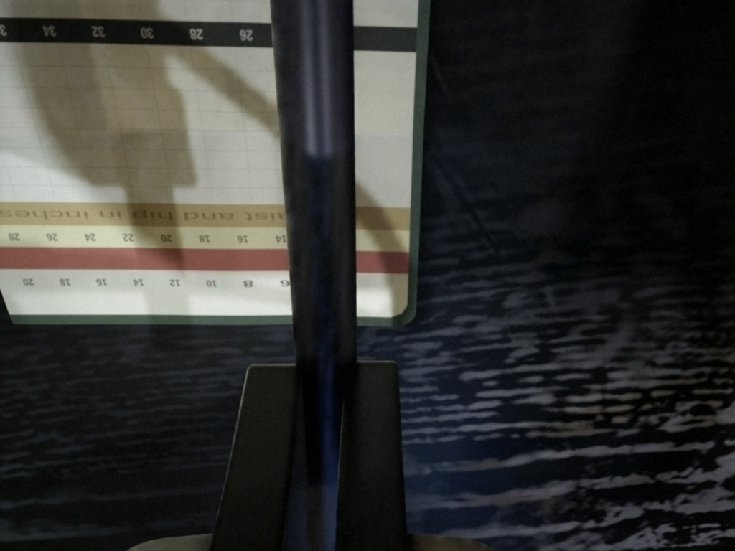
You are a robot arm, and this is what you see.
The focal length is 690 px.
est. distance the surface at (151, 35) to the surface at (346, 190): 7.4 centimeters
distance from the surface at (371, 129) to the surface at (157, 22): 4.4 centimeters
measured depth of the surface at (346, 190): 7.6 centimeters
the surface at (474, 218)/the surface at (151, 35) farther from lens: The surface at (474, 218)
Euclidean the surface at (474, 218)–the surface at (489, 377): 4.7 centimeters
